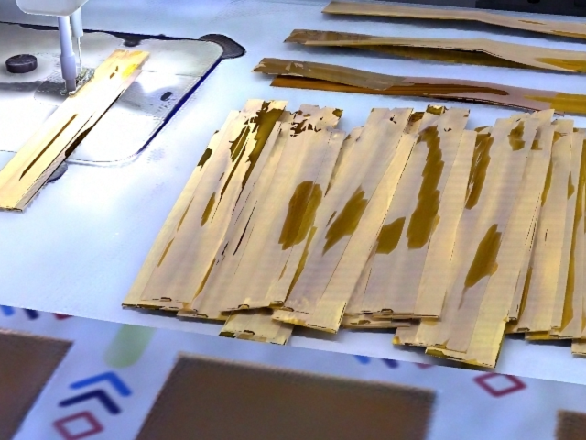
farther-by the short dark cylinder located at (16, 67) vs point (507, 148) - 14.1 centimetres.
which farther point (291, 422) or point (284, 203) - Point (284, 203).
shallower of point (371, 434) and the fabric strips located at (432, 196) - Point (371, 434).
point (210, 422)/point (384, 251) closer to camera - Point (210, 422).
